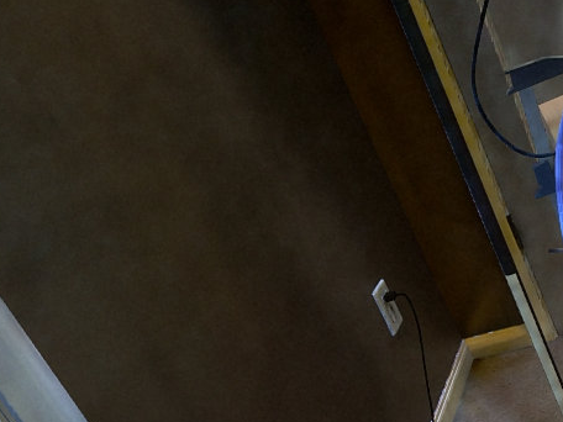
- Pixel (304, 70) is further than pixel (205, 36) by how much (feet)? Format: JSON
- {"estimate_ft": 1}
- Pixel (373, 376) is further than pixel (10, 207) by how much (feet)? Format: JSON
- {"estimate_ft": 2}
- Pixel (415, 128) is further than pixel (180, 153) by how much (feet)? Format: JSON
- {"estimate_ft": 2}
- Estimate the camera's range to pixel (130, 363). Use feet. Format: JSON
- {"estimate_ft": 3}
- how far is pixel (415, 128) from pixel (130, 363) in real life
Use feet. Format: JSON
- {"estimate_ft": 3}
